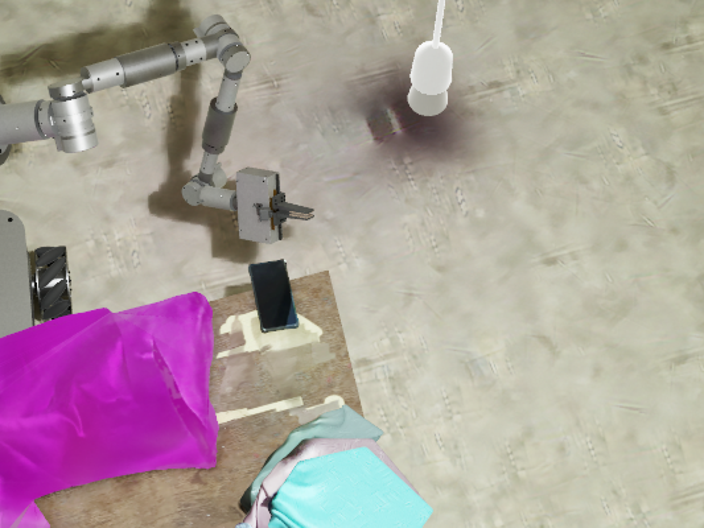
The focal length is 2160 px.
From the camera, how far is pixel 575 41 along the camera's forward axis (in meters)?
5.937

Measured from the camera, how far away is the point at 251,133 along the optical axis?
18.843 feet

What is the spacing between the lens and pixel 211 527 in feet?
14.248

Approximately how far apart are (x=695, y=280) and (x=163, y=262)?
1.376m

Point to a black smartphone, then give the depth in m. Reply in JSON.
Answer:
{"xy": [268, 277], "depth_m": 4.606}

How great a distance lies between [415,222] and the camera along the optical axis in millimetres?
5637

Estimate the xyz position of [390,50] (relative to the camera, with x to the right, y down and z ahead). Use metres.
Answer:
(0.105, -0.582, 5.893)

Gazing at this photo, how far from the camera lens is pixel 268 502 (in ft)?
13.967

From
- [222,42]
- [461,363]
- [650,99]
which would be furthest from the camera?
[650,99]

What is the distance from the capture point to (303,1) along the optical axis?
595.7 cm

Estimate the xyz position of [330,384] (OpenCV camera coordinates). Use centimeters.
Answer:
(-4.4, 25.2, 450.8)

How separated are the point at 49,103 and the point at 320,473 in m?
0.918

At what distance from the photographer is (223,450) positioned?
4.424m

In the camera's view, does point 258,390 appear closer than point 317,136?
Yes

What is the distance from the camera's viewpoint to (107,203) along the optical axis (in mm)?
5619

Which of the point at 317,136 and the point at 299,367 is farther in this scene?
the point at 317,136

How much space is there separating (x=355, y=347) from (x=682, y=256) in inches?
35.34

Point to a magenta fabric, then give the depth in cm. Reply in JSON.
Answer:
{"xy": [24, 391], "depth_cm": 443.8}

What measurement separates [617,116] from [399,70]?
60.2cm
